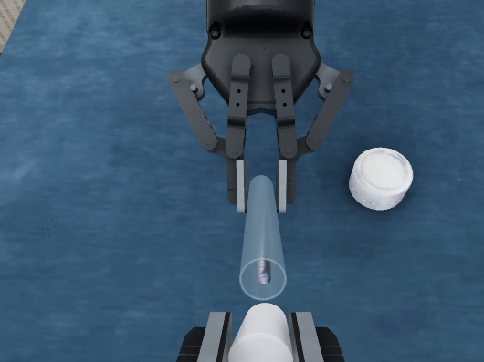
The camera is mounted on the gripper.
Operator: Of the white round lid near (x=370, y=184) and the clear tube near (x=263, y=248), which is a longer way from the camera?
1) the clear tube
2) the white round lid
Robot: 2
Operator: For the white round lid near (x=370, y=184), is its width over 25 millimetres?
1) No
2) Yes
Robot: 2
Operator: Work out how far the white plug is from the camera's viewpoint.
1) 14 millimetres
2) 29 millimetres
3) 127 millimetres
4) 61 millimetres
Robot: 3
